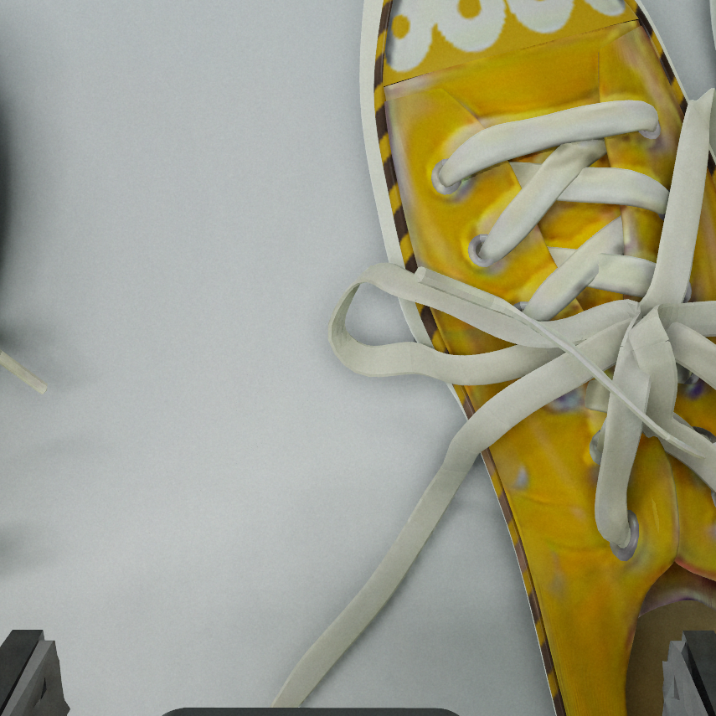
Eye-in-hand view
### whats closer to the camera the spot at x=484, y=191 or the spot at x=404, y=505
the spot at x=484, y=191

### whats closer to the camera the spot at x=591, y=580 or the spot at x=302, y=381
the spot at x=591, y=580

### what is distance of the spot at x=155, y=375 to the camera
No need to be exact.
29 cm

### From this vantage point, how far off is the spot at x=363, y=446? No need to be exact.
29 cm

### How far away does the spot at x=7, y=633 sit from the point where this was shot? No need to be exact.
29 cm

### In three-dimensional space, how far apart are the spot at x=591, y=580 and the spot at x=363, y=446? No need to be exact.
8 cm

